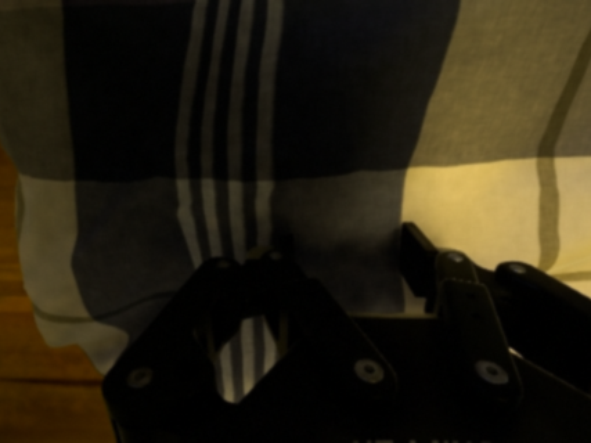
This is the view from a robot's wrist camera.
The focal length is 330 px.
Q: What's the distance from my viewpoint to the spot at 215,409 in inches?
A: ~3 in
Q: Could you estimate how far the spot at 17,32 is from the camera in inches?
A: ~6 in
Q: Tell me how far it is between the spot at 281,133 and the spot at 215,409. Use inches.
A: ~4 in
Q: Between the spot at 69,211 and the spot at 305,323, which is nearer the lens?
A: The spot at 305,323
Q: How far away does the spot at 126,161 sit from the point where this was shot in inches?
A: ~6 in
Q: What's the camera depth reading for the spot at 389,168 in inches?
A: ~6 in
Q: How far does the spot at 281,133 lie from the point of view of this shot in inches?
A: ~5 in
